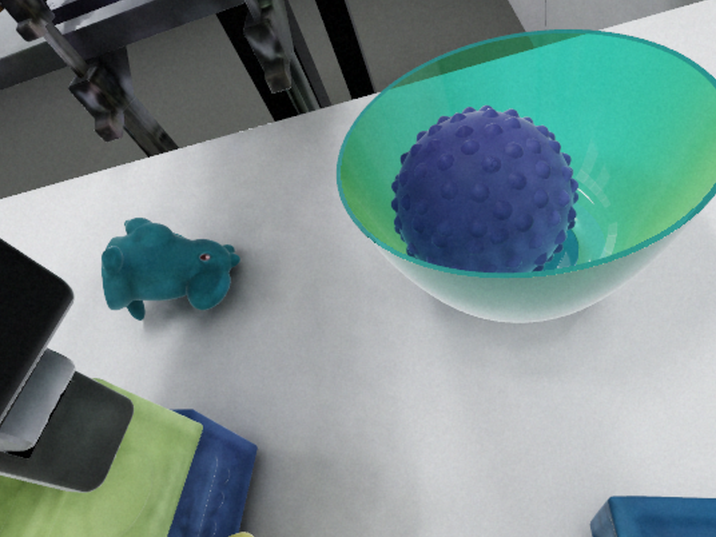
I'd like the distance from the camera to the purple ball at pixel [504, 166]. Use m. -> 0.165m
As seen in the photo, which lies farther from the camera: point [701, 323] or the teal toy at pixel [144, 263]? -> the teal toy at pixel [144, 263]
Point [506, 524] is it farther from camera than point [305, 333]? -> nope
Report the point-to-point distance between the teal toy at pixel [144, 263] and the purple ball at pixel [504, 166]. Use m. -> 0.212m
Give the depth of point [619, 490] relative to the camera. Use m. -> 0.162m
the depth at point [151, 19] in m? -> 0.390m
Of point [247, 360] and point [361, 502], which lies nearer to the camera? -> point [361, 502]
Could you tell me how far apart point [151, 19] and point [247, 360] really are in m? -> 0.333m
